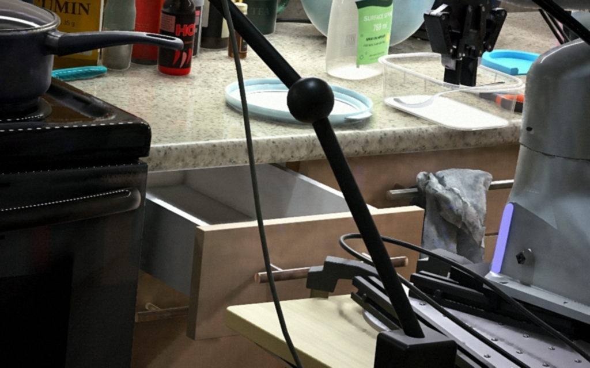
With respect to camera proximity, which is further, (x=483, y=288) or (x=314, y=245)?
(x=314, y=245)

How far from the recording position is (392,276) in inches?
81.74

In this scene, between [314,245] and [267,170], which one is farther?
[267,170]

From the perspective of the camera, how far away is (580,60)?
7.413 ft

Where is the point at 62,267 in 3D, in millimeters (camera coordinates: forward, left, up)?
(2550, 257, -93)

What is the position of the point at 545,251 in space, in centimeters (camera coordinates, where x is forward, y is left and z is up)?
(227.8, -24.8, -6.7)

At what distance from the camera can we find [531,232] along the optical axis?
2.289 metres

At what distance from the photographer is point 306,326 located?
2.265m

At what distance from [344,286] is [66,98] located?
0.388 meters

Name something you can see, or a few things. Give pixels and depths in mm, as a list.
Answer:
- dark saucepan (23,80): 2550 mm

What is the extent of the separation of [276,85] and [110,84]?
0.218m

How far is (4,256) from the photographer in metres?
2.502

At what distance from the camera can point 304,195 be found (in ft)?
9.272

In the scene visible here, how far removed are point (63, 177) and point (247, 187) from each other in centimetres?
45.1

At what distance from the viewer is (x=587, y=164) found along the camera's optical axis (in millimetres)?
2273

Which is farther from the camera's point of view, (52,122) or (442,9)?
(442,9)

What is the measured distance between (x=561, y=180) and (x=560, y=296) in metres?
0.115

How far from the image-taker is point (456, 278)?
92.82 inches
